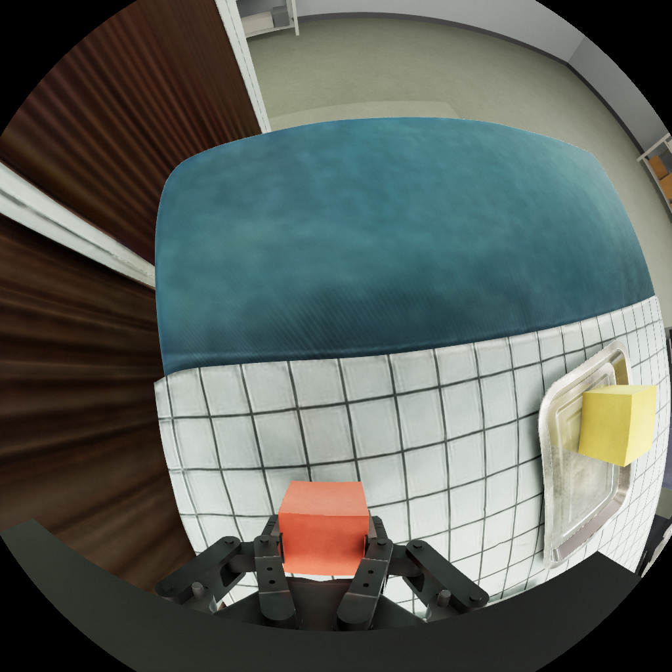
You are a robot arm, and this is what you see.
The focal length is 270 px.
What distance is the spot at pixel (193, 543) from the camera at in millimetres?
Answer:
About 180 millimetres.
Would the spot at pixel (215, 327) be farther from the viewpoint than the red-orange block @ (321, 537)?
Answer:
Yes
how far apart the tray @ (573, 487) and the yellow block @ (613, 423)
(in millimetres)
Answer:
My estimate is 97 millimetres.
